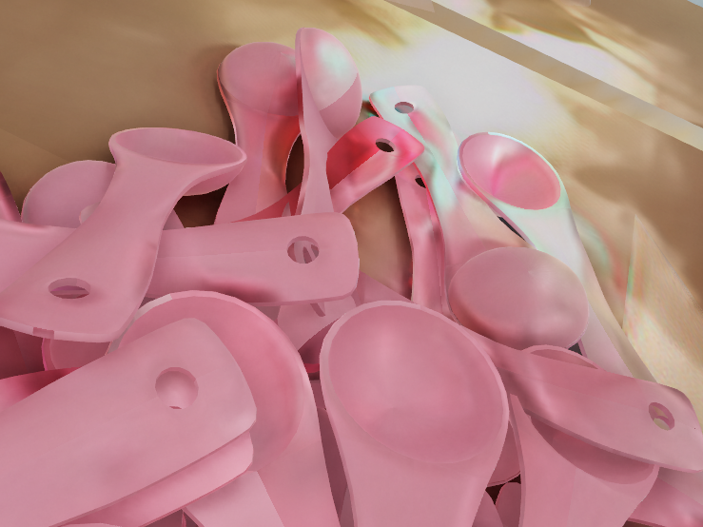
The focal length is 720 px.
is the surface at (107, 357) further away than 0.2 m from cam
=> No
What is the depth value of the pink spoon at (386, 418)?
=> 0.142 m
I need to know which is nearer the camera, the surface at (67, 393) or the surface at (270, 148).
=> The surface at (67, 393)
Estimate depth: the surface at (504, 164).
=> 0.248 m
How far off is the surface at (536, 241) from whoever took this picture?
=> 0.216 m
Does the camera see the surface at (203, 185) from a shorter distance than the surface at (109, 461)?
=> No
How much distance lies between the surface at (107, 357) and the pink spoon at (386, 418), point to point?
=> 0.059 m
